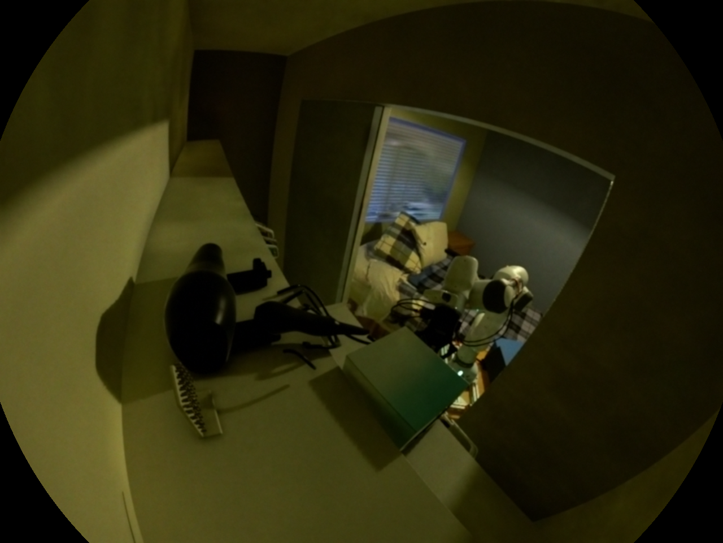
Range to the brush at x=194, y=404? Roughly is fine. approx. 0.18 m
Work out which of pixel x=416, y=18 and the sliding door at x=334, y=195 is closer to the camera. pixel x=416, y=18
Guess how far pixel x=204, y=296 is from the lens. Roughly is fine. approx. 0.24 m
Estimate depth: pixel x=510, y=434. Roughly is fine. approx. 0.60 m
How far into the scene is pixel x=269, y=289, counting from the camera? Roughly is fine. approx. 0.42 m
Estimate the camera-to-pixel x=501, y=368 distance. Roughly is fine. approx. 1.11 m
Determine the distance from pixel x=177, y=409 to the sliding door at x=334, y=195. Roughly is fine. approx. 1.18 m
